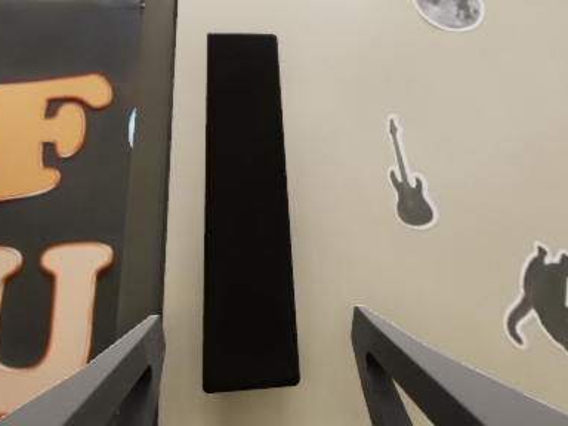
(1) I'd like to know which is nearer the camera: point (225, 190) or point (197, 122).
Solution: Point (225, 190).
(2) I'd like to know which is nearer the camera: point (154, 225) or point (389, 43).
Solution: Point (154, 225).
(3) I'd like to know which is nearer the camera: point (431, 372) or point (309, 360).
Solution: Point (431, 372).
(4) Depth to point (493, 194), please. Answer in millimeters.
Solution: 175 mm.
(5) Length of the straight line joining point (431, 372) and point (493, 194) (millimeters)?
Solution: 139 mm.
